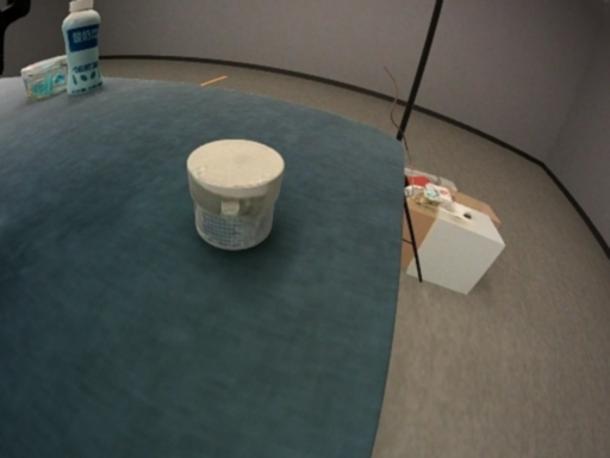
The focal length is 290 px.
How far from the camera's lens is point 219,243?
6.39 inches

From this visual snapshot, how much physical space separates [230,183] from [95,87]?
44.4 cm

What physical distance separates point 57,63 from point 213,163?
1.666 feet

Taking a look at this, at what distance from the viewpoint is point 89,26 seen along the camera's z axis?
0.285 metres

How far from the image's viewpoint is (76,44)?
289 millimetres

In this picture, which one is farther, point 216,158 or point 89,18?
point 89,18

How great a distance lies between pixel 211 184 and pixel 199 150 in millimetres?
35

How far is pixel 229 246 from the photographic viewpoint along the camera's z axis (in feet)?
0.535

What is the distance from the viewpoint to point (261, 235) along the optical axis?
17.0 centimetres

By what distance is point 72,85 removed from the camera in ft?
1.077

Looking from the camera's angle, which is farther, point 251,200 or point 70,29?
point 70,29

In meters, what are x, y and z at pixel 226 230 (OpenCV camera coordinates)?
(-0.043, 0.001, 0.155)

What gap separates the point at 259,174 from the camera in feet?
0.476

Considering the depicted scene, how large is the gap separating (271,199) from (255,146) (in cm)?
3.9

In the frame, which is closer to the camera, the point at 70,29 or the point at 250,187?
the point at 250,187

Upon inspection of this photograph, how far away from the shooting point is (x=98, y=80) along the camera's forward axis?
358 mm

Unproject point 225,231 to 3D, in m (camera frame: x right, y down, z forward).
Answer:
(-0.044, 0.002, 0.156)

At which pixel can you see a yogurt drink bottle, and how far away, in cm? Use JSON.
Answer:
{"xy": [91, 78], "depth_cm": 34.2}

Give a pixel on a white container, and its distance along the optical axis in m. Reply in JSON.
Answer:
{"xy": [221, 237], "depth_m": 0.159}
